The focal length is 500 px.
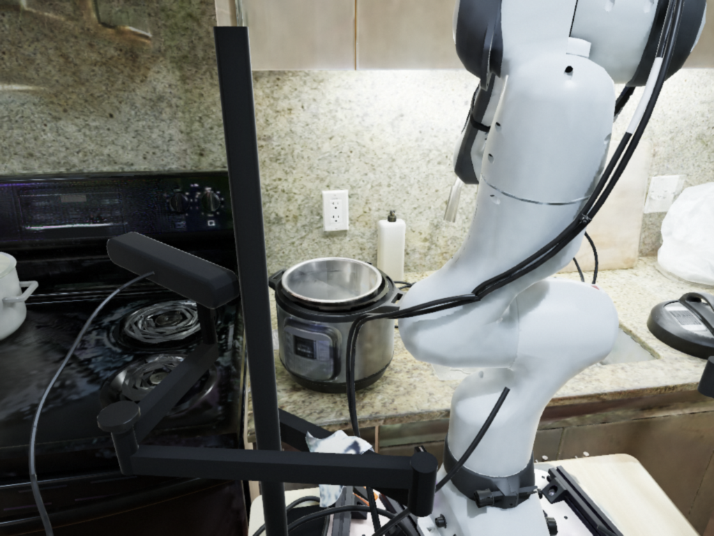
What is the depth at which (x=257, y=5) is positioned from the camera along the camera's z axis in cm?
89.8

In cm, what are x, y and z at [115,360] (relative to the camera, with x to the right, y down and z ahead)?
(-48.1, 18.4, 100.1)

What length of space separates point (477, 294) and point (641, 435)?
2.785 feet

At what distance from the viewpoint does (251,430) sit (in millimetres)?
900

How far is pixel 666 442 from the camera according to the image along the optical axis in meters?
1.138

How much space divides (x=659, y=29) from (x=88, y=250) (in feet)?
4.049

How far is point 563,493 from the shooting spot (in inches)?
31.84

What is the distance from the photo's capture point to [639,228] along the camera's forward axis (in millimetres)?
1499

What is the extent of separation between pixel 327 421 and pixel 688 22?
2.540 ft

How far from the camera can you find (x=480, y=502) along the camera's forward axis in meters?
0.613

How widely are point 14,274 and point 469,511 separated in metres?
1.011

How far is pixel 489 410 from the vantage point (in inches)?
24.08

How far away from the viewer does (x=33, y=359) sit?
1001mm

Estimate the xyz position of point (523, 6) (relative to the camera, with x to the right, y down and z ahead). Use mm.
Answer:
(146, -229, 440)

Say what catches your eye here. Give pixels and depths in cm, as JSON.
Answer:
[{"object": "white soap bottle", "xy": [390, 230], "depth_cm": 137.1}]

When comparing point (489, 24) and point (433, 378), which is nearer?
point (489, 24)

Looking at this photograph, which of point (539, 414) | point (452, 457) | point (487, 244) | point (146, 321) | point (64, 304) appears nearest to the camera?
point (487, 244)

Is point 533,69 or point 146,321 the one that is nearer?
point 533,69
